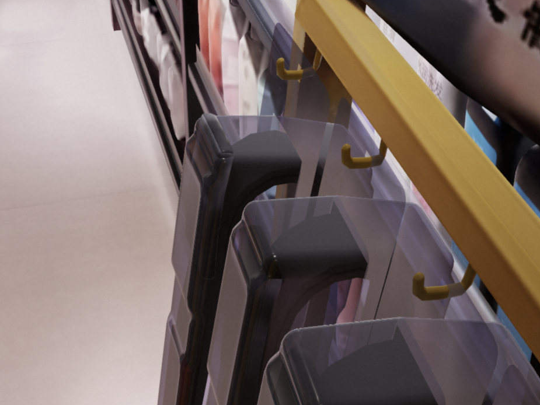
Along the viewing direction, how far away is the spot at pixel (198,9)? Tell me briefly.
About 1.657 metres.
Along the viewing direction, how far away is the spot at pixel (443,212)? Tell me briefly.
About 0.362 metres.
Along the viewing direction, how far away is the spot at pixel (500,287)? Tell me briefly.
About 0.327 metres.
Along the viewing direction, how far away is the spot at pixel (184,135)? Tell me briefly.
About 2.226 metres.
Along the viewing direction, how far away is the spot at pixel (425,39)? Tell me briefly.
About 0.430 metres.
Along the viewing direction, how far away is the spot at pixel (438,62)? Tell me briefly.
About 0.423 metres.
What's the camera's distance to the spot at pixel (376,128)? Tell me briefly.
It's roughly 0.414 metres from the lens.
